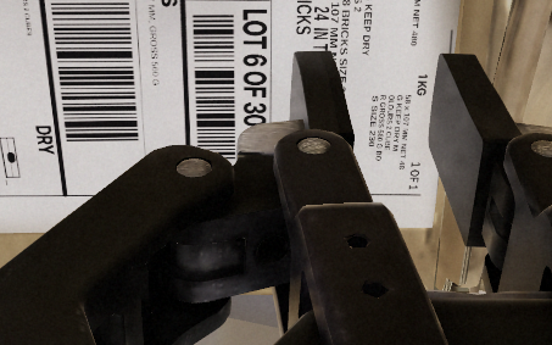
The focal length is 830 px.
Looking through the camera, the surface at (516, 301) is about 10.0 cm away.
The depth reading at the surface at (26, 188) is 25.0 cm.
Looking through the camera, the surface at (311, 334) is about 9.4 cm away.
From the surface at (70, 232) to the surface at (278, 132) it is 4.7 cm.
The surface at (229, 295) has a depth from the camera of 12.7 cm.
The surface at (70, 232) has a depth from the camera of 10.5 cm.
